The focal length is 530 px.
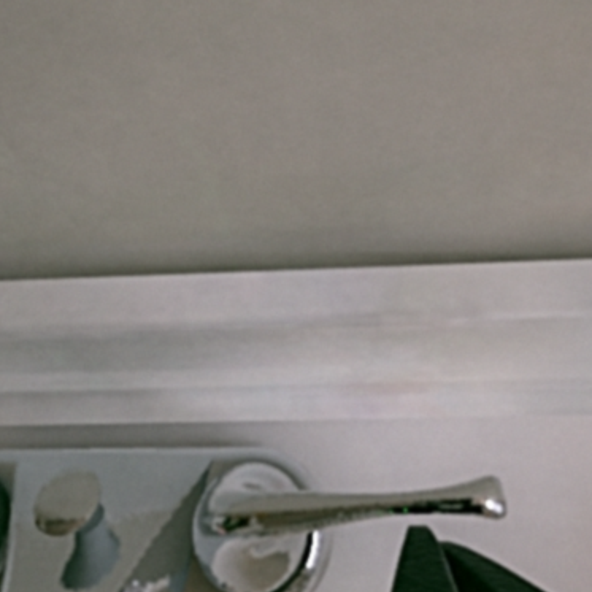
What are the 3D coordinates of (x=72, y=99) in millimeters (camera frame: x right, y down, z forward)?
(-49, -44, 115)

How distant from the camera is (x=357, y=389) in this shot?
0.210 metres

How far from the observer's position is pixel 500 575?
114 millimetres

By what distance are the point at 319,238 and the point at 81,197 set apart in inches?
2.80

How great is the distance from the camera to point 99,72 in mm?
108

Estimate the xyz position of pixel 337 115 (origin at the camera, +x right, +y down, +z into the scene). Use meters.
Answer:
(0.010, -0.042, 0.118)

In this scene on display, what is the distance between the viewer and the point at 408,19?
0.095 m

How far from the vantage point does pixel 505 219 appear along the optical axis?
0.517 ft

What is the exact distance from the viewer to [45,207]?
154mm

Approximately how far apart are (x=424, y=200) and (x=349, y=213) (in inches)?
0.86

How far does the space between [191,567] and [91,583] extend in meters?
0.031

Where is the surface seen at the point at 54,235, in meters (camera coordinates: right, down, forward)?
(-0.075, -0.020, 0.168)

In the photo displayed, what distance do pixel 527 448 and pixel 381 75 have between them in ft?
0.501

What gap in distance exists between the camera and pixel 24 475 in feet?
0.624

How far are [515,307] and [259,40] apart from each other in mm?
102

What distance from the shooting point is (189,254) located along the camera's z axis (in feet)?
0.587

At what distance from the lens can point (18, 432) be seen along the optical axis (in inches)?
8.78
